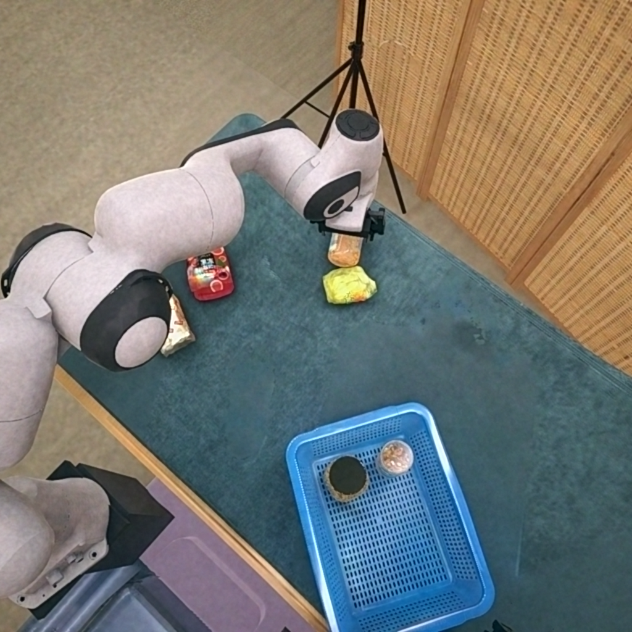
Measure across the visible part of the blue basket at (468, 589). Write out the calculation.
Real size ≈ 27.3 cm
Endpoints: (308, 550), (465, 503)
Size in pixels = sqrt((465 - 308)^2 + (550 - 503)^2) = 164 px
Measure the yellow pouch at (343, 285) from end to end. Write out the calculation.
Real size ≈ 10.2 cm
Endpoints: (325, 289), (372, 280)
Size in pixels = sqrt((372 - 325)^2 + (289 - 280)^2) = 48 px
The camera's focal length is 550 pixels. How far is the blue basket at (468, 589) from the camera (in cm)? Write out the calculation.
Depth = focal length * real size / size in pixels = 550 * 27.3 / 164 = 91.6 cm
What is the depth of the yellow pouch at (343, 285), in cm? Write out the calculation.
Depth = focal length * real size / size in pixels = 550 * 10.2 / 48 = 116.9 cm
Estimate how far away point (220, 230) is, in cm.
67.9
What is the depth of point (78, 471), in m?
1.03
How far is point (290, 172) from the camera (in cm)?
84.4
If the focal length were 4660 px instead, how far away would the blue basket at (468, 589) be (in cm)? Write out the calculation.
Depth = focal length * real size / size in pixels = 4660 * 27.3 / 164 = 775.7 cm
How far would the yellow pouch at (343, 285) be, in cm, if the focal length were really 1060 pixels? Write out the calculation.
Depth = focal length * real size / size in pixels = 1060 * 10.2 / 48 = 225.2 cm
